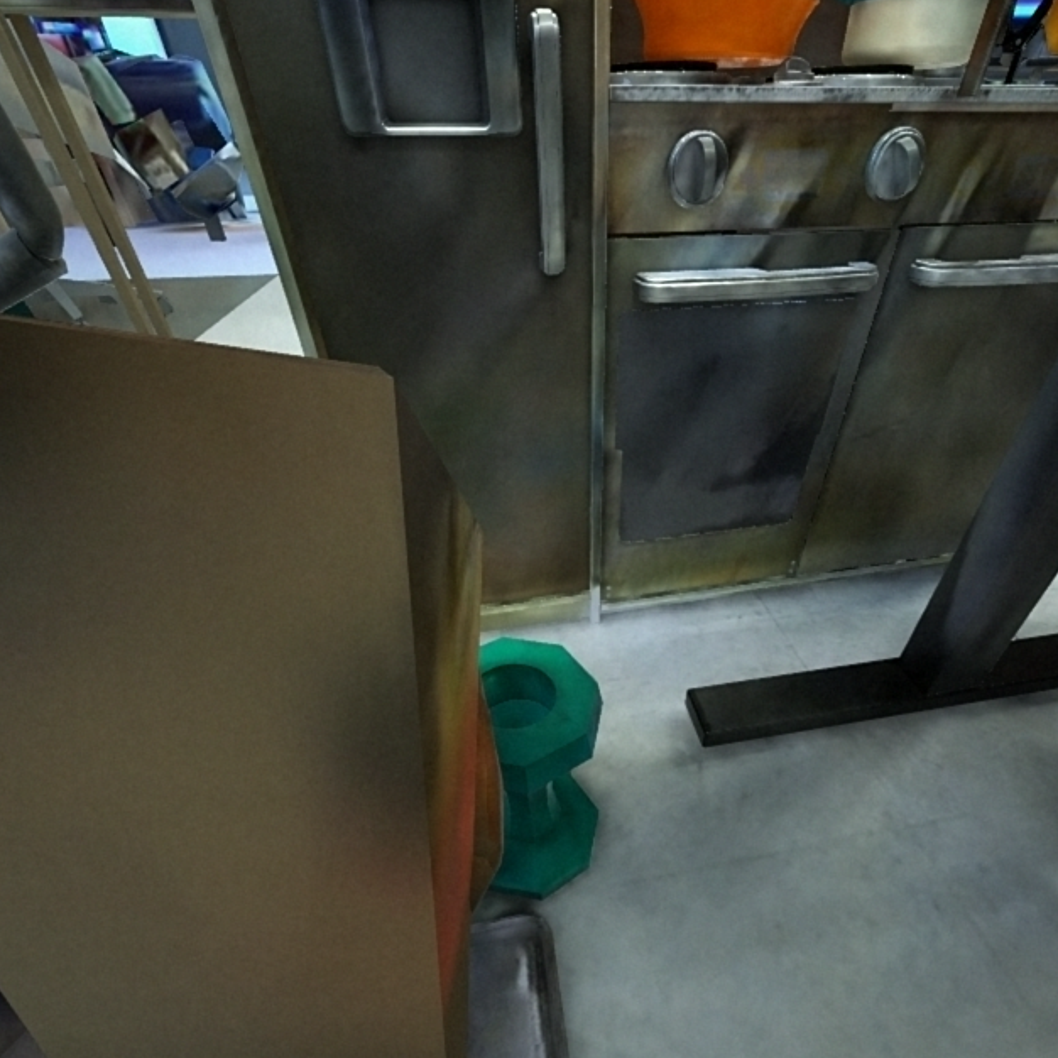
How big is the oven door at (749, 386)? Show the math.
True size: about 42.6 cm
Edges: (746, 579), (753, 233)
Size in the image = sqrt((753 - 746)^2 + (579 - 233)^2) = 346 px
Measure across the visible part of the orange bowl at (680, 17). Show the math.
True size: about 13.4 cm
Edges: (644, 24), (802, 24)
Size in the image = 802 - 644 = 158 px
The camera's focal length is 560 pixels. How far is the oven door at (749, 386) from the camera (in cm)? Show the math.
Depth = focal length * true size / size in the image = 560 * 42.6 / 346 = 68.9 cm
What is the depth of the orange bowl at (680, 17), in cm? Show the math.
Depth = focal length * true size / size in the image = 560 * 13.4 / 158 = 47.5 cm
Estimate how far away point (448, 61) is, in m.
0.44
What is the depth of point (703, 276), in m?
0.52
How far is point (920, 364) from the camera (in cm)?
65.2
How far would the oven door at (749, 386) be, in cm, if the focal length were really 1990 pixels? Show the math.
Depth = focal length * true size / size in the image = 1990 * 42.6 / 346 = 245.0 cm
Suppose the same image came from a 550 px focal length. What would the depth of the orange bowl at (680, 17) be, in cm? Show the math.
Depth = focal length * true size / size in the image = 550 * 13.4 / 158 = 46.6 cm
